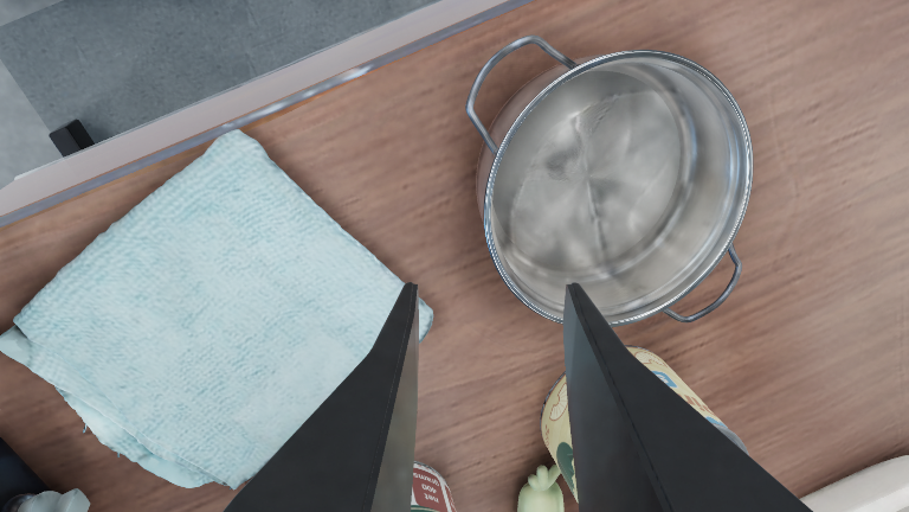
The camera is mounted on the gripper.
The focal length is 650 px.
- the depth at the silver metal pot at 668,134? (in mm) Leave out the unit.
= 250
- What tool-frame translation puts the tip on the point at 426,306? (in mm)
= left by 19, down by 52, forward by 88
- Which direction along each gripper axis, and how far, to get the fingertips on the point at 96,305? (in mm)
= left by 128, down by 35, forward by 60
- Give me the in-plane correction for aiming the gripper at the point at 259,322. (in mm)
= left by 78, down by 49
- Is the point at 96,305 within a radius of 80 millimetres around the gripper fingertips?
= No.
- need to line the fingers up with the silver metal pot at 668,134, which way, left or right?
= right
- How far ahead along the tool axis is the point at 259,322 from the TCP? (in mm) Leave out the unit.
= 72
